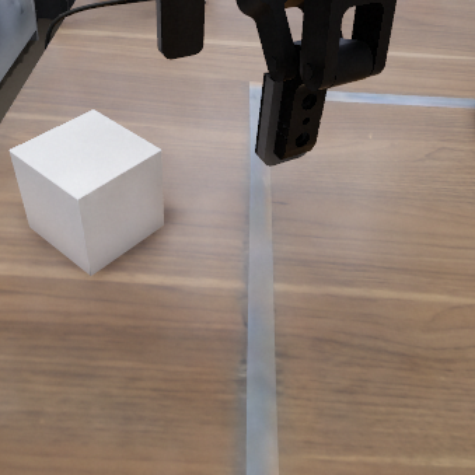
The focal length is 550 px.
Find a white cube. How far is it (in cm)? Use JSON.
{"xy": [65, 184], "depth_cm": 31.6}
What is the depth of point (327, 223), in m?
0.403
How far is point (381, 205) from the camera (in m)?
0.421
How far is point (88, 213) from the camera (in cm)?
32.1
